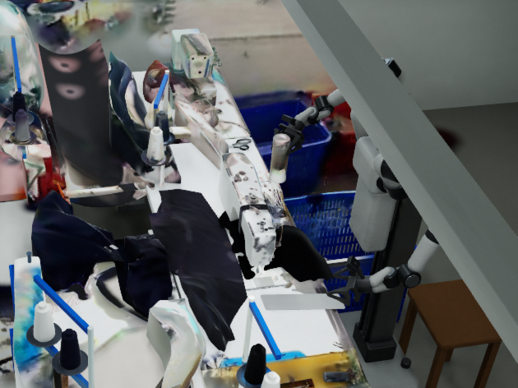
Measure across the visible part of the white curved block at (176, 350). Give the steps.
Actual size: about 15.7 cm
Endpoints: (158, 354), (206, 345)
Size in the image = sqrt((206 - 158)^2 + (354 - 345)^2) = 49 px
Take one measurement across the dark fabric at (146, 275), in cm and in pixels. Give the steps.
Actual size: about 15.5 cm
Endpoints: (127, 277), (169, 273)
Size in the image = sqrt((169 - 127)^2 + (277 - 273)^2) = 42 px
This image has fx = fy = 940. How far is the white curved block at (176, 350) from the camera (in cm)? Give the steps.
Distance = focal length * actual size / size in the image = 940 * 15.7 / 49 = 301.2 cm
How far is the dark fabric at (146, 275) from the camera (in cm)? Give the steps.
Distance = focal length * actual size / size in the image = 940 * 15.5 / 42 = 346.9 cm
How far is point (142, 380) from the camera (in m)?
2.990
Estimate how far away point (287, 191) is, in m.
4.981
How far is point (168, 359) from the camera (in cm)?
297.5
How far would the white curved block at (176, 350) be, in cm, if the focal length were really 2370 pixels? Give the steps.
Distance = focal length * actual size / size in the image = 2370 * 15.7 / 49 = 759.4 cm
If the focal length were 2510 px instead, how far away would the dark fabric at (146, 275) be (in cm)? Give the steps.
Distance = focal length * actual size / size in the image = 2510 * 15.5 / 42 = 926.3 cm
